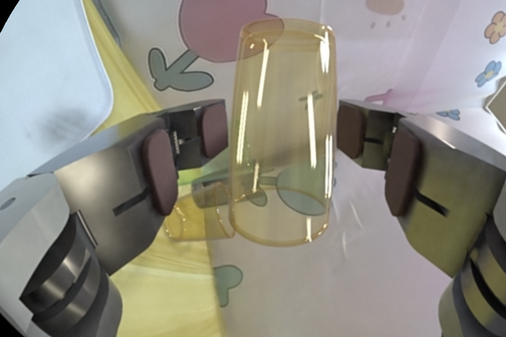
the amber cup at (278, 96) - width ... 6.6 cm
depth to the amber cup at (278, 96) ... 10.5 cm
